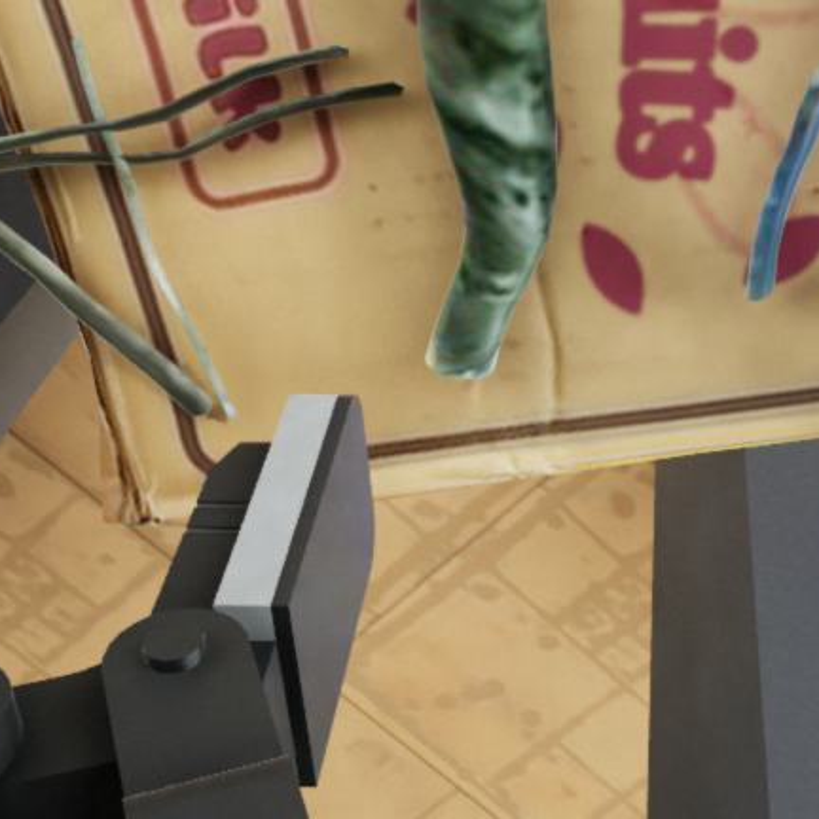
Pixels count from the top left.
[request] Along the tool's pointing axis, how far past the tip is the surface at x=675, y=76?
[reply] Around 154 mm forward.
[request] In this picture, how far from the camera is the surface at x=6, y=146?
[reply] Depth: 321 mm.
[request] What's the sideways correction so the jaws line up with the surface at x=675, y=76?
[reply] Looks like 8 mm right.
[request] How far is it, along the gripper's heading, from the fingertips to the surface at x=353, y=249?
[reply] The surface at x=353, y=249: 151 mm.
[request] Which side would I find the surface at x=6, y=146 on relative to my fingers, left or right?
[reply] Confirmed: left.
